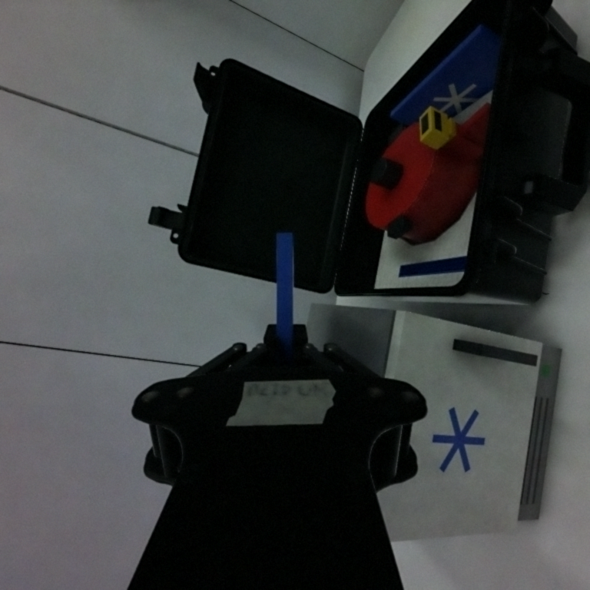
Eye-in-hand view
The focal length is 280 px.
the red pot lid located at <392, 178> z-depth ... 30.3 cm
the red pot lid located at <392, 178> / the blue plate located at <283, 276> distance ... 23.2 cm
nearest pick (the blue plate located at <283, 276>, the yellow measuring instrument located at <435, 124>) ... the blue plate
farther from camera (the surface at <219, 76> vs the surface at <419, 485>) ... the surface at <219, 76>
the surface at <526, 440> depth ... 19.4 cm
